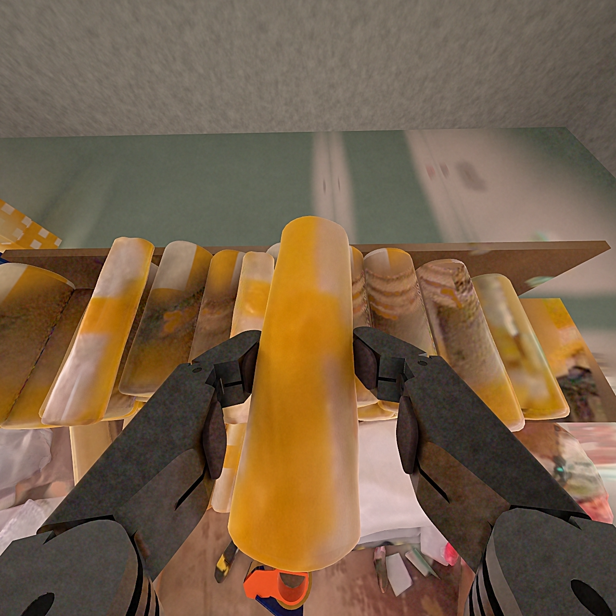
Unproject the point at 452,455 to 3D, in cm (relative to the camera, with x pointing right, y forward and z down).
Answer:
(4.7, 6.7, 4.7)

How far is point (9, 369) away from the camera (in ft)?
1.025

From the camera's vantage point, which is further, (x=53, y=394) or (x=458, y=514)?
(x=53, y=394)

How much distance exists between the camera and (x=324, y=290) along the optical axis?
15.5cm

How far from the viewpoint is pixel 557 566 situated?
1.72 inches

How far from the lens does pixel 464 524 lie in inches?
2.62

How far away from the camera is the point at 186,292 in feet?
1.078

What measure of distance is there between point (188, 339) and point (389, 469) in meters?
0.546

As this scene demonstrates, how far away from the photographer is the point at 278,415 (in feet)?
0.373

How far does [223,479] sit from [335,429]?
0.597 meters

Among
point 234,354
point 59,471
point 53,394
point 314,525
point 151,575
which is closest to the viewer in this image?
point 151,575

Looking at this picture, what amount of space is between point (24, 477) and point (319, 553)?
103.4 centimetres

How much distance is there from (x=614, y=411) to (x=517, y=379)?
1.486 feet

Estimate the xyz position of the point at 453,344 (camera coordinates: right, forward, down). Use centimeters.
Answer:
(20.0, 28.4, 5.1)

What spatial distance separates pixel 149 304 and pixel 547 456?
0.953 metres

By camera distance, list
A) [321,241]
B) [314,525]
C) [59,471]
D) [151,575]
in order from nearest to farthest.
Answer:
[151,575] → [314,525] → [321,241] → [59,471]

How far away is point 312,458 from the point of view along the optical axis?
10.6 cm

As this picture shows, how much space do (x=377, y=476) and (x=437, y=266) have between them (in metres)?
0.500

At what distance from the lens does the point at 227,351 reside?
5.50 inches

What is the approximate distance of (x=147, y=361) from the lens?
0.272 metres

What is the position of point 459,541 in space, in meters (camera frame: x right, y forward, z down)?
(0.051, 0.069, 0.078)

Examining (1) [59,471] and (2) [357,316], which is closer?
(2) [357,316]
